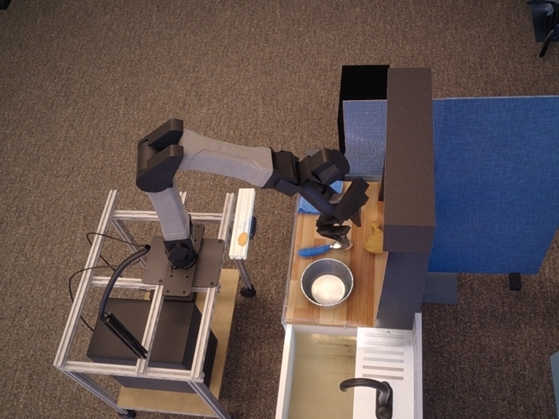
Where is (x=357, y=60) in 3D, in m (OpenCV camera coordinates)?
(0.326, -0.625, 2.461)

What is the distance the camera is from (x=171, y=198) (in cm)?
117.8

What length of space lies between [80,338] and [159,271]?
679 millimetres

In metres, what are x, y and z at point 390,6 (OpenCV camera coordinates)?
(0.492, -0.905, 2.616)

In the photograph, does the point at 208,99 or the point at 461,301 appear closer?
the point at 461,301

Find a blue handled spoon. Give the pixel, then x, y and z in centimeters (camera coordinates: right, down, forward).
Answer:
(325, 249), at (10.9, 9.3, 138.5)

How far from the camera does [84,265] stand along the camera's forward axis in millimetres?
2086

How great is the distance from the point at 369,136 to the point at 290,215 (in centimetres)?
73.1

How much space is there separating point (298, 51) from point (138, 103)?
2.363 ft

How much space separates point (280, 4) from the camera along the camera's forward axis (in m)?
2.72

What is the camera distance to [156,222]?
2147 millimetres

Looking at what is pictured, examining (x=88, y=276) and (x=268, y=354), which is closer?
(x=88, y=276)

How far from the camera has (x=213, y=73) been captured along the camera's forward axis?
252.9 centimetres

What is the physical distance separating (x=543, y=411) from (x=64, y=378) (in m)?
1.44

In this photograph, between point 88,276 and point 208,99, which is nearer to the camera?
point 88,276

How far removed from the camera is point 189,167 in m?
1.09

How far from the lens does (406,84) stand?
3.489 feet

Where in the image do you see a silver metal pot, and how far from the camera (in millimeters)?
(320, 279), 1357 millimeters

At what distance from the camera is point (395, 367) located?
4.019ft
